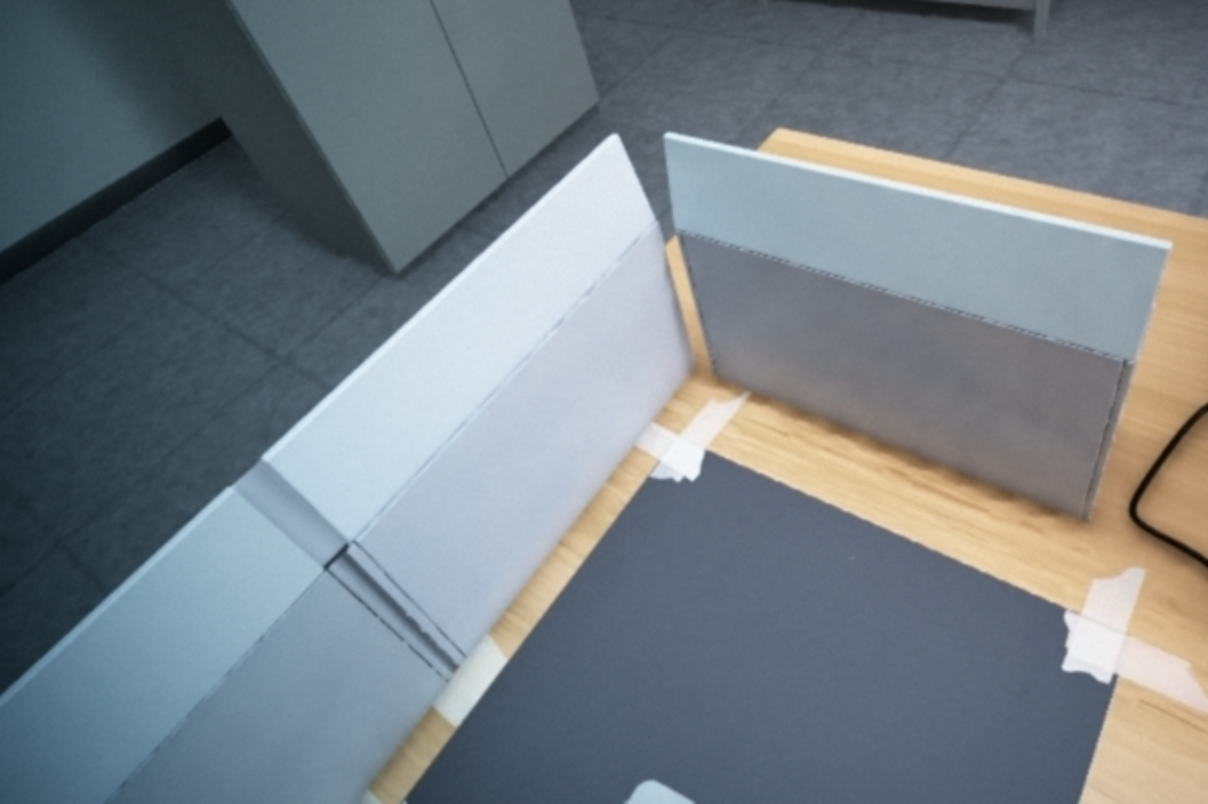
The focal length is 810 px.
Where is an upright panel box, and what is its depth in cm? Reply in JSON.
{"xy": [994, 354], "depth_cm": 56.5}
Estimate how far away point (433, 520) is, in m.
0.57
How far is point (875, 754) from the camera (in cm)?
54.8
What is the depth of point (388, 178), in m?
2.09
